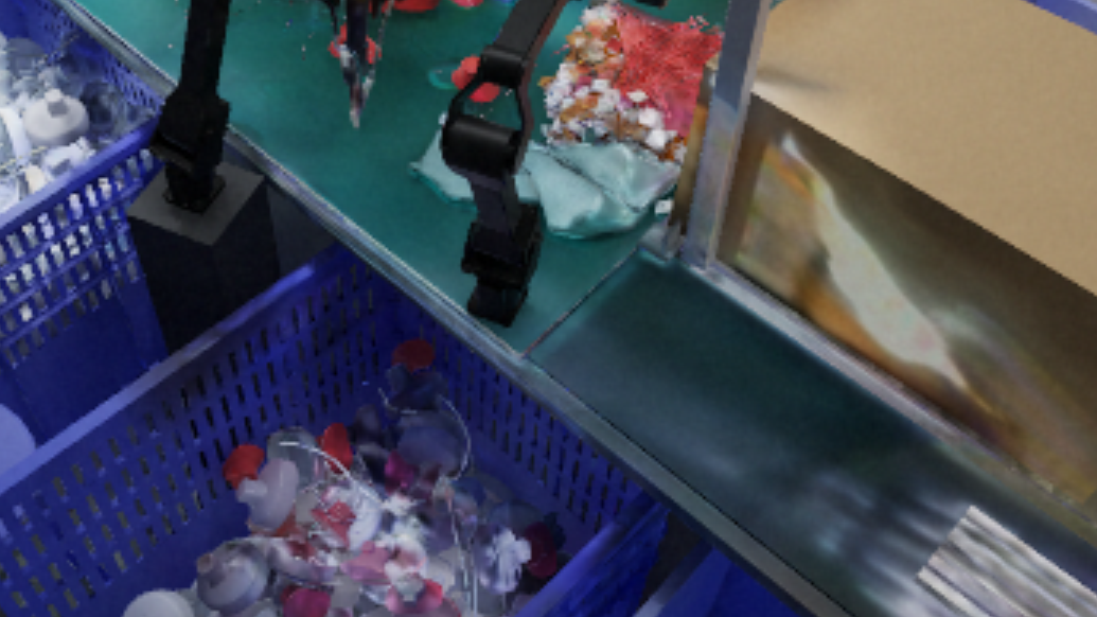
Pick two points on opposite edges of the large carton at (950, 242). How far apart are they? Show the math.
True size: about 48.7 cm
Endpoints: (871, 362), (1091, 32)
Size in the image = sqrt((1091 - 871)^2 + (362 - 32)^2) = 397 px
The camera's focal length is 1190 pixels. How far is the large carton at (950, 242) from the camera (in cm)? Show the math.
Depth = focal length * true size / size in the image = 1190 * 48.7 / 397 = 146.0 cm
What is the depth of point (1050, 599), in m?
1.302
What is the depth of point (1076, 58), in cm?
144.0
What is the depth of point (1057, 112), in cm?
137.8
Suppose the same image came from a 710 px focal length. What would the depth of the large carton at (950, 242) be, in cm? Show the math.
Depth = focal length * true size / size in the image = 710 * 48.7 / 397 = 87.1 cm
